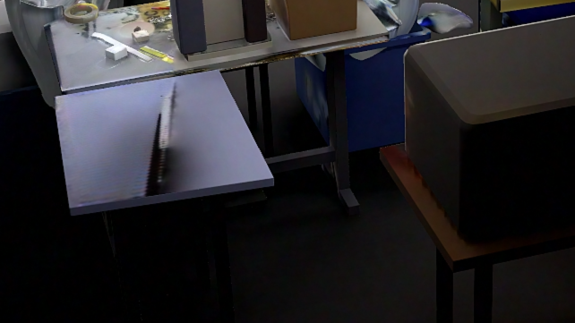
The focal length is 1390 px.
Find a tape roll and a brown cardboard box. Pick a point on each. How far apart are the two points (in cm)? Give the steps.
Tape roll: at (82, 19), depth ≈ 466.2 cm
Brown cardboard box: at (312, 0), depth ≈ 438.7 cm
Difference in the image plane ≈ 75.6 cm
Depth difference = 466.2 - 438.7 = 27.5 cm
Straight-line distance = √(difference in the image plane² + depth difference²) = √(75.6² + 27.5²) = 80.4 cm
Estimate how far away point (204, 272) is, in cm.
450.2
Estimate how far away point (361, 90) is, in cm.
509.0
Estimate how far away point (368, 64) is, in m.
5.05
